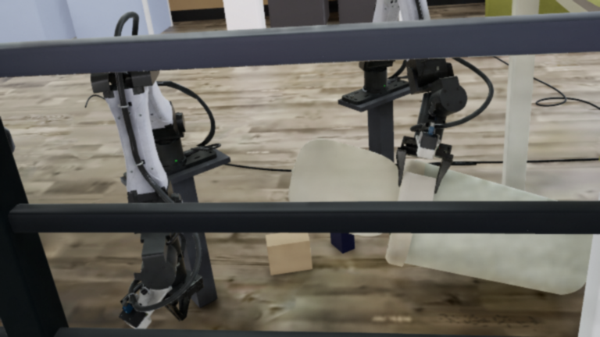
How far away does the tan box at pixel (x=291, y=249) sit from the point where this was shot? Around 1.47 m.
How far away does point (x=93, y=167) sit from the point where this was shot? Around 2.20 m.
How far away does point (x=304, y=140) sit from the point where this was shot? Around 2.25 m.
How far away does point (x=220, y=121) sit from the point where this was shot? Around 2.52 m.
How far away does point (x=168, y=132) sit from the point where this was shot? Around 1.17 m.
